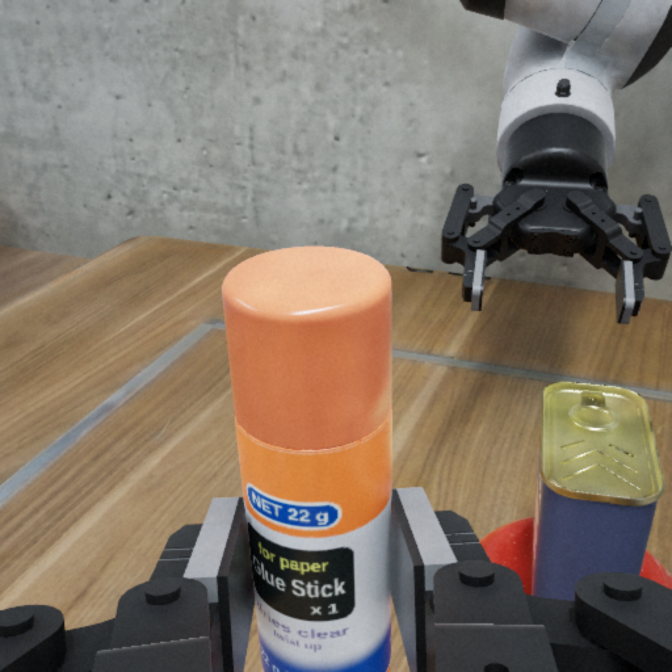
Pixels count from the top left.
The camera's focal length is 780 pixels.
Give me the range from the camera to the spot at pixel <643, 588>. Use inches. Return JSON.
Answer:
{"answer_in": 4.1}
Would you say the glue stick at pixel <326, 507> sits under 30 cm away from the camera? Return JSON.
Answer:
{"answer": true}
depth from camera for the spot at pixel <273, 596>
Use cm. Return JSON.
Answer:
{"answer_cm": 14.2}
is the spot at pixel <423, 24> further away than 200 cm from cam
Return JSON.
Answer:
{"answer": false}
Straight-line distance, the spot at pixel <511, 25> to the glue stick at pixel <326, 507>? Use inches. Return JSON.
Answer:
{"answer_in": 31.7}
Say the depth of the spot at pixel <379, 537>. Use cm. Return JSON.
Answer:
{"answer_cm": 13.9}
